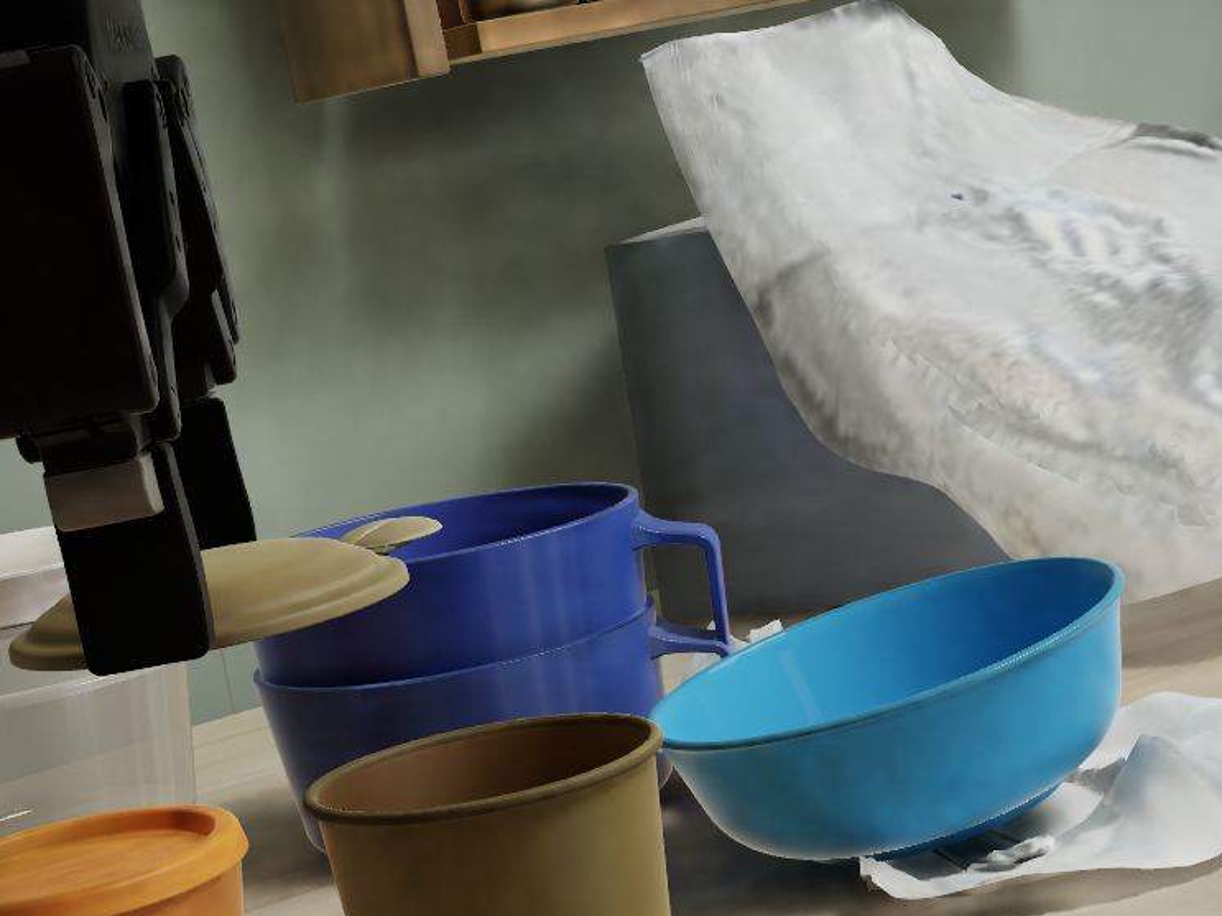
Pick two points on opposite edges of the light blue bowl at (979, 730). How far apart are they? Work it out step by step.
Real size ≈ 10.0 cm
Opposite edges: (692, 793), (1121, 650)
Size in pixels = √((1121 − 692)² + (793 − 650)²) = 452 px
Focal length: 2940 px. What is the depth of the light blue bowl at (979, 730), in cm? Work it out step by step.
Distance from the camera = focal length × real size ÷ size in pixels = 2940 × 10.0 ÷ 452 = 65.0 cm
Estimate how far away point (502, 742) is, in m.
0.600
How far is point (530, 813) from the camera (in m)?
0.537
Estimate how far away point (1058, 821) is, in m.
0.668
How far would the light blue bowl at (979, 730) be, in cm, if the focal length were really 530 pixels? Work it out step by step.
Distance from the camera = focal length × real size ÷ size in pixels = 530 × 10.0 ÷ 452 = 11.7 cm
